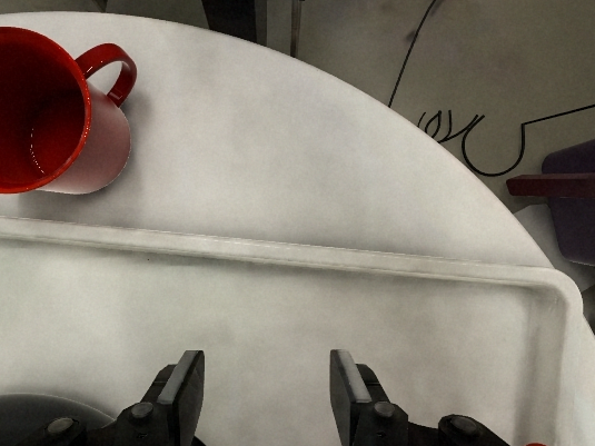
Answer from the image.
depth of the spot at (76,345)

0.272 meters.

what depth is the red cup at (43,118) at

0.272 meters.

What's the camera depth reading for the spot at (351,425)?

0.109 meters.

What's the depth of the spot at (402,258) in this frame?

0.265 meters.

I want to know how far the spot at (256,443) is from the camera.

0.284 meters.

